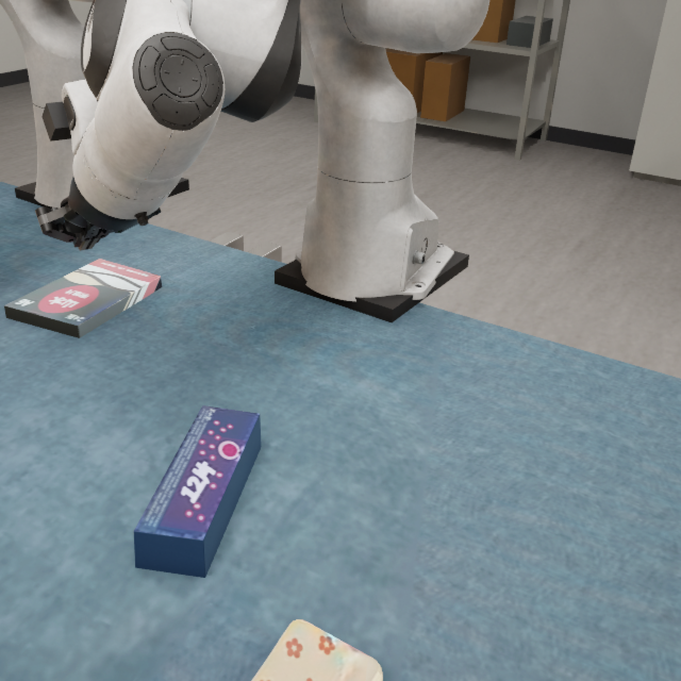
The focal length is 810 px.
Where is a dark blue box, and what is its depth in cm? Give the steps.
Pixel: (219, 466)
Opposite edges: (163, 476), (235, 507)
Apparent span = √((235 - 163)² + (507 - 476)²) = 78 px
True span ≈ 6.3 cm
Depth = focal length × true span / apparent span = 810 × 6.3 / 78 = 65.4 cm
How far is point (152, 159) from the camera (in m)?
0.626
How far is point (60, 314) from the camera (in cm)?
88.7
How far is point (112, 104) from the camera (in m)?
0.607
